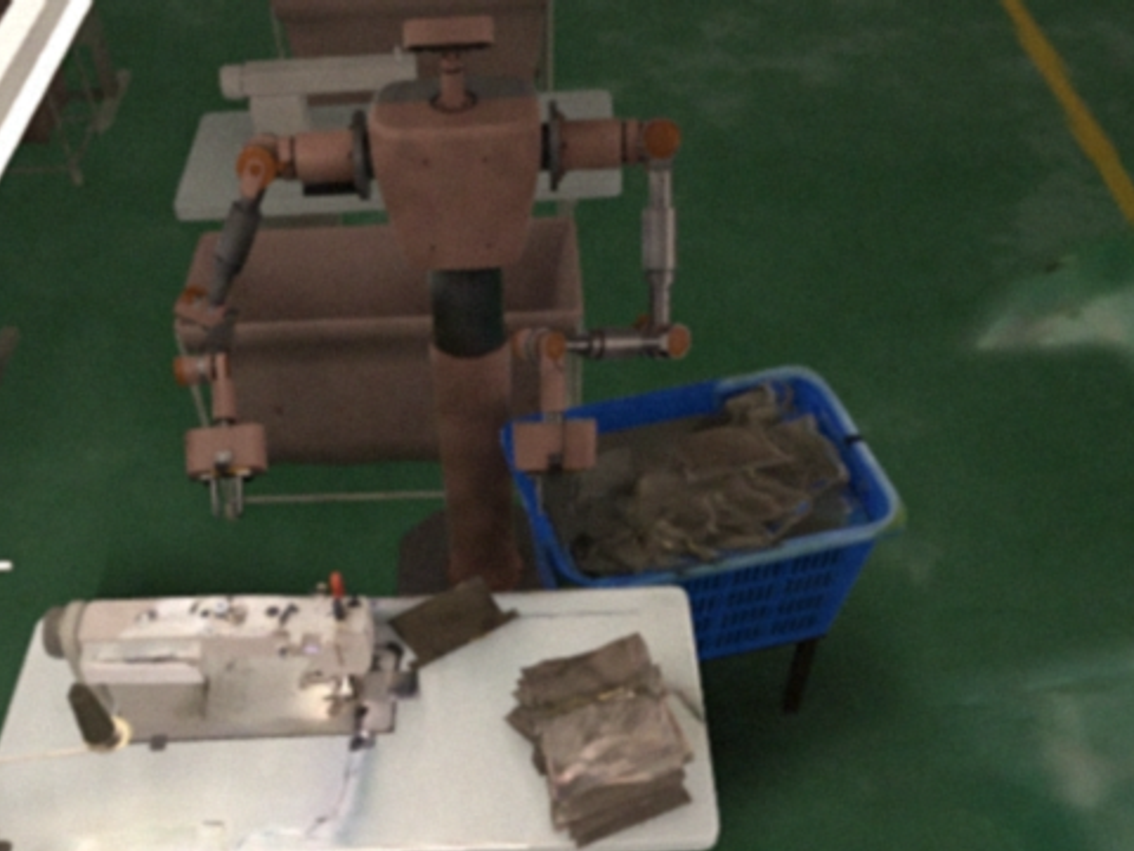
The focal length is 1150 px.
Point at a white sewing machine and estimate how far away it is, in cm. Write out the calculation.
Position in the image: (187, 653)
Endpoints: (68, 665), (396, 658)
Apparent size = sqrt((396 - 68)^2 + (665 - 658)^2) = 328 px
Actual size: about 54.9 cm
Depth = focal length * actual size / apparent size = 1150 * 54.9 / 328 = 192.5 cm
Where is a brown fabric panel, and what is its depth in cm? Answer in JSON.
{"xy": [435, 618], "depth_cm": 208.6}
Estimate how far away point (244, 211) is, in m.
2.337
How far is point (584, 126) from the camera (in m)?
2.175
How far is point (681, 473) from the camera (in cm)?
239.2
